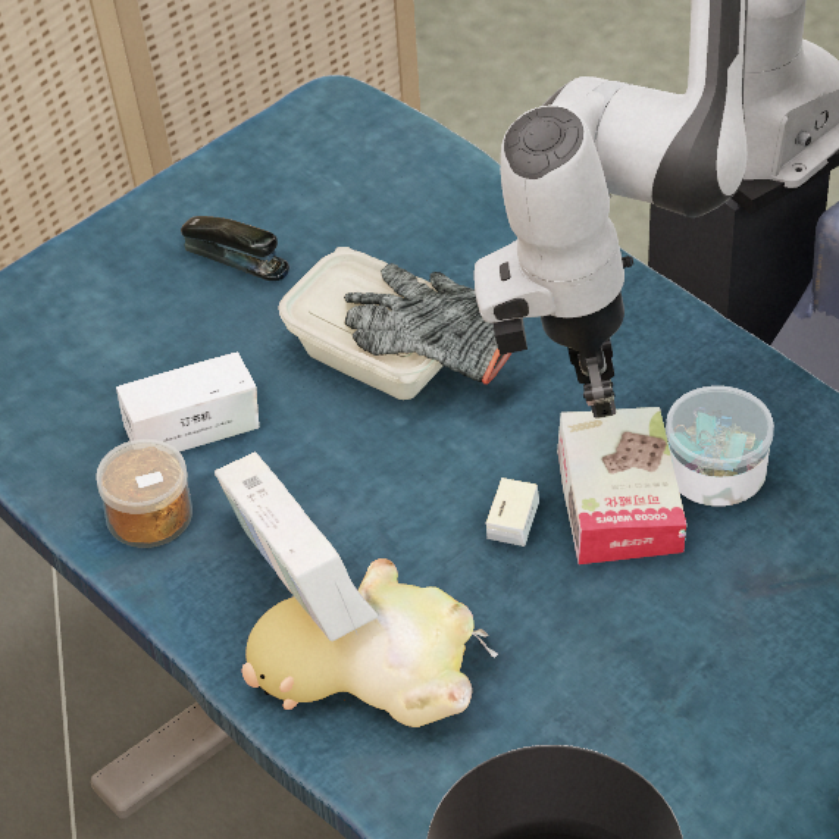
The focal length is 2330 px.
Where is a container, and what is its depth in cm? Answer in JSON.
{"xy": [372, 378], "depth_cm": 234.9}
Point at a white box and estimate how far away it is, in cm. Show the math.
Location: (213, 413)
Endpoints: (124, 426), (255, 387)
Size in pixels = √((255 − 124)² + (426 − 387)²) = 137 px
Physical size ≈ 13.7 cm
Depth = focal length × physical size / size in pixels = 2330 × 13.7 / 137 = 233.0 cm
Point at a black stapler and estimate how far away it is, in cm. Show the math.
Location: (232, 251)
Endpoints: (183, 224), (287, 263)
Size in pixels = √((287 − 183)² + (263 − 224)²) = 111 px
Physical size ≈ 12.0 cm
Depth = focal length × physical size / size in pixels = 2330 × 12.0 / 111 = 251.9 cm
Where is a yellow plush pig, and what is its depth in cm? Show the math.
Location: (284, 642)
Endpoints: (282, 602), (465, 709)
Size in pixels = √((465 − 282)² + (709 − 602)²) = 212 px
Physical size ≈ 19.4 cm
Depth = focal length × physical size / size in pixels = 2330 × 19.4 / 212 = 213.2 cm
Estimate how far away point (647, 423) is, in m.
2.25
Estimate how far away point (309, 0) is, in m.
3.18
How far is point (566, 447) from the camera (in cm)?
223.4
